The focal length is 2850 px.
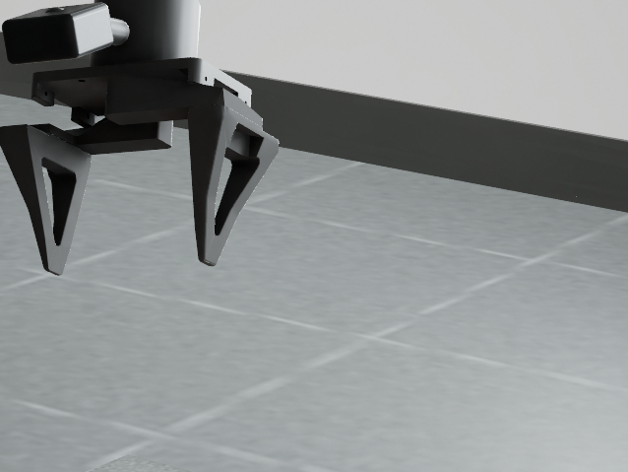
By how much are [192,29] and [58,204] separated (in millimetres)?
120

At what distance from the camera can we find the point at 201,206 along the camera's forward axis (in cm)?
145.9

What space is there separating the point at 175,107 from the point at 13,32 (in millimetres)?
94

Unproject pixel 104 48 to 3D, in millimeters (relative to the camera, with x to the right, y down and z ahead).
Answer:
(-110, -98, 1496)

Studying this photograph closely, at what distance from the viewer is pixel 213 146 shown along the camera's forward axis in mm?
1451

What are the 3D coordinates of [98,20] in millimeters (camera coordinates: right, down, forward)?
(-108, -108, 1434)

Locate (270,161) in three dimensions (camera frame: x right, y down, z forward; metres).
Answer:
(-0.023, -0.039, 1.499)

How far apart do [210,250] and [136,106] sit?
8.4 cm

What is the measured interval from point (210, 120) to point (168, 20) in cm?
7.5

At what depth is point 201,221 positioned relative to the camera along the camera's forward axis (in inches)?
57.48

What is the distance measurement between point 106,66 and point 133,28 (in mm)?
25

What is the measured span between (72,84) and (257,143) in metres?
0.104

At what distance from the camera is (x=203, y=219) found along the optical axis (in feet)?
4.788

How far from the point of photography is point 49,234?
150.6 cm

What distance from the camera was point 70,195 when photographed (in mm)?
1534

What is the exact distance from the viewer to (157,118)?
148.1 centimetres

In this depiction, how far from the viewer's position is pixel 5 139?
4.932 ft

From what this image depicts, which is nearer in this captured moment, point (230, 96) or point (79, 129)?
point (230, 96)

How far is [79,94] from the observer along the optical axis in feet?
4.988

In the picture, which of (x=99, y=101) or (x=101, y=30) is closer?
(x=101, y=30)
